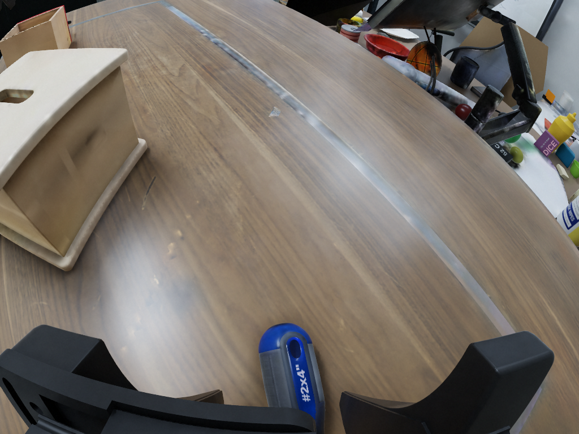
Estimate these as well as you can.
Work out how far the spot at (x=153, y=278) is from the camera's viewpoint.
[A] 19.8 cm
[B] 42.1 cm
[A] 19.8 cm
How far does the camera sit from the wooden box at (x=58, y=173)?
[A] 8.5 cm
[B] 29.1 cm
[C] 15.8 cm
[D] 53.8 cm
[C] 15.8 cm
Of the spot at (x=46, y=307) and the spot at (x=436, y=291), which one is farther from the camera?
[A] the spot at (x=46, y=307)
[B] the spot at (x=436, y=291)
[B] the spot at (x=436, y=291)
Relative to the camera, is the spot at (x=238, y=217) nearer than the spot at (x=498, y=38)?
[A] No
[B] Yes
[B] Yes
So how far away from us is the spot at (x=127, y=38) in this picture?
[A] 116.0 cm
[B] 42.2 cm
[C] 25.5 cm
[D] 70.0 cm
[B] 42.2 cm
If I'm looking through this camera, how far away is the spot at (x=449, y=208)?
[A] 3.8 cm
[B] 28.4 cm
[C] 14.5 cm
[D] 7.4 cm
[B] 28.4 cm
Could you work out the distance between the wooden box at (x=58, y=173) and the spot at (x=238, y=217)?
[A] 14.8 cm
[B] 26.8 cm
[A] 14.8 cm
